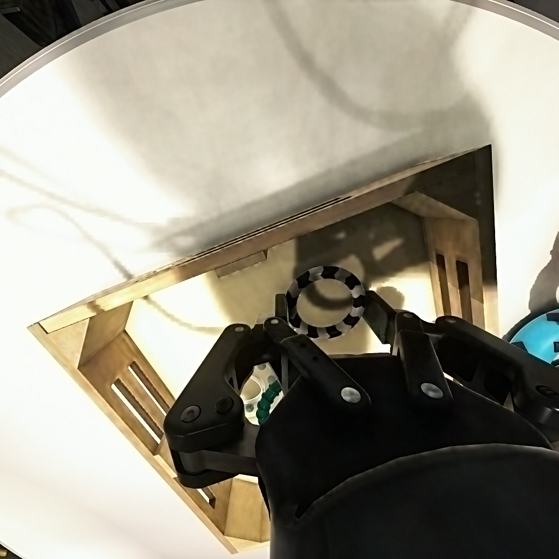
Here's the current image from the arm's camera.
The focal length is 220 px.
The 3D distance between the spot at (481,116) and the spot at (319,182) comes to 12 cm.
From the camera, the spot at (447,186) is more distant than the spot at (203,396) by 4 cm.
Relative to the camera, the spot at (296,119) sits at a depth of 15 cm.
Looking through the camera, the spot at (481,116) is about 15 cm away.
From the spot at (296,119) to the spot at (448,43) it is 10 cm.
